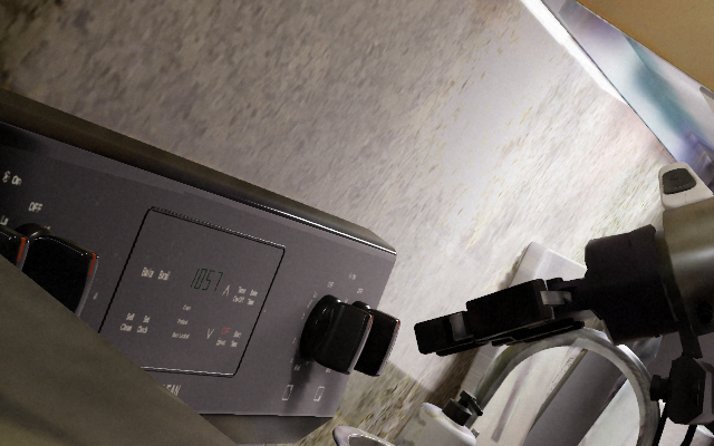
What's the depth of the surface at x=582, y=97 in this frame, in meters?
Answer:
1.99
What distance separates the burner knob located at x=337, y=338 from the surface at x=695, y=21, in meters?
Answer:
0.38
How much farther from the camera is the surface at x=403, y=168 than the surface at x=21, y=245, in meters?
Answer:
0.85
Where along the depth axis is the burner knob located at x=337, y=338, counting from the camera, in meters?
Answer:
1.28
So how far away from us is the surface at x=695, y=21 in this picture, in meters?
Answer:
1.40
